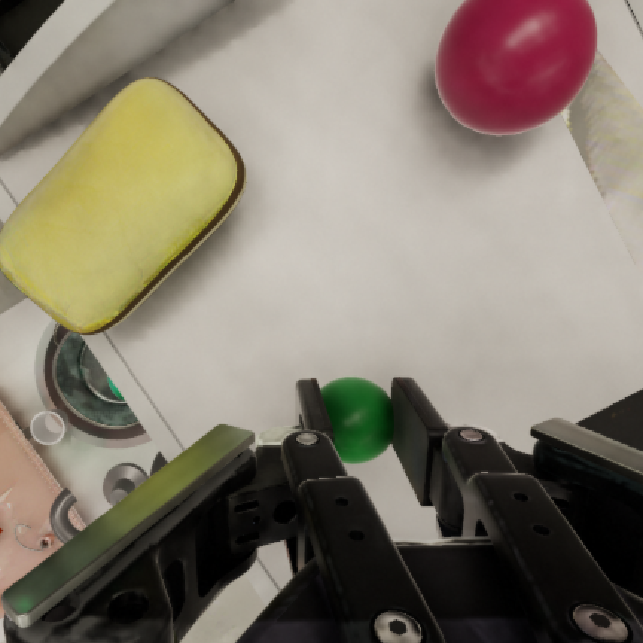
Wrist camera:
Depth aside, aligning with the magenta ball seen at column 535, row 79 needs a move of 55 millimeters right and 98 millimeters up.
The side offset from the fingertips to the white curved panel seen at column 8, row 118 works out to 118 millimeters left.
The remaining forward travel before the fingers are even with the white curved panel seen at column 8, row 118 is 47 millimeters.
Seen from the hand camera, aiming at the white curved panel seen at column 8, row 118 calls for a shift up.
